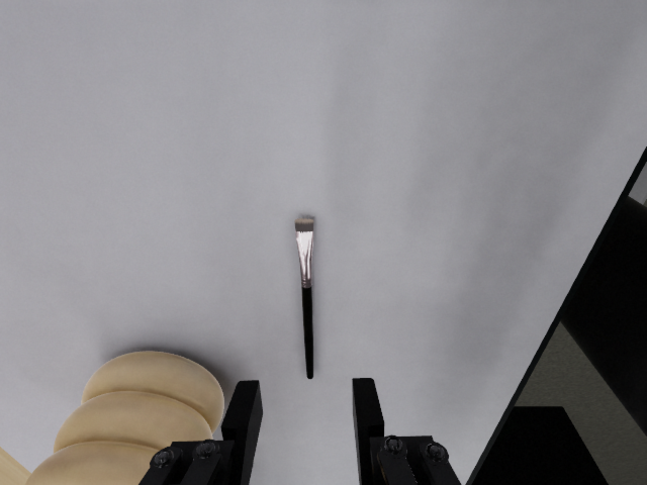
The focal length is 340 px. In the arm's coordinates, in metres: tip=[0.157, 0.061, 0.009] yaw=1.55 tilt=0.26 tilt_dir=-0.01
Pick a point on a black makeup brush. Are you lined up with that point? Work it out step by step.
Black makeup brush: pixel (303, 252)
Where the gripper would land: (313, 239)
Gap right in the picture ≈ -0.006 m
Gap up in the picture ≈ -0.007 m
Picture right, in the arm's axes = (cos(yaw), sin(yaw)) = (cos(1.55), sin(1.55)) = (0.021, 1.000)
Picture up, in the arm's axes = (-sin(yaw), cos(yaw)) = (-1.000, 0.021)
Move = gap right × picture right + gap up × picture up = -0.006 × (0.021, 1.000) + (-0.007) × (-1.000, 0.021) = (0.007, -0.006) m
Target = tip + move = (0.157, 0.061) + (0.007, -0.006) = (0.164, 0.055) m
Distance to move = √(0.007² + (-0.006)²) = 0.009 m
Lined up (within 0.02 m)? 0.009 < 0.02, so yes
